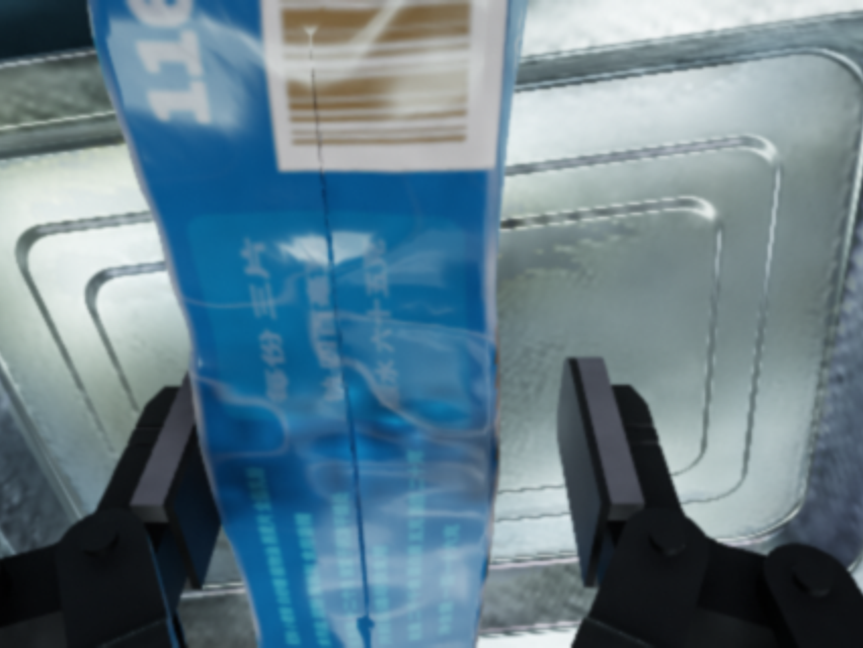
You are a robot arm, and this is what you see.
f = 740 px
Does reaching point column 88, row 235 mean moving the hand left or right? Left
how far ahead of the gripper tips is point column 624, row 23 along its axis 0.024 m
Test item: indicate whether point column 624, row 23 is located left or right of the gripper. Right
how much to nudge the hand left or right for point column 699, row 466 Right by 0.080 m
how much further forward from the jaw tips to point column 699, row 466 0.031 m
